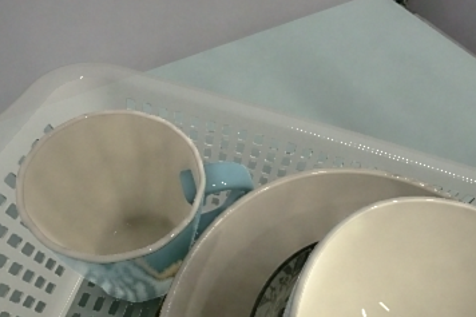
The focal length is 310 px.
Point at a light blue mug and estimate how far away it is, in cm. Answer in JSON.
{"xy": [131, 170], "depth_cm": 20.3}
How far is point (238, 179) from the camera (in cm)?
17.3
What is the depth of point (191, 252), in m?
0.141
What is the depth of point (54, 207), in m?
0.167
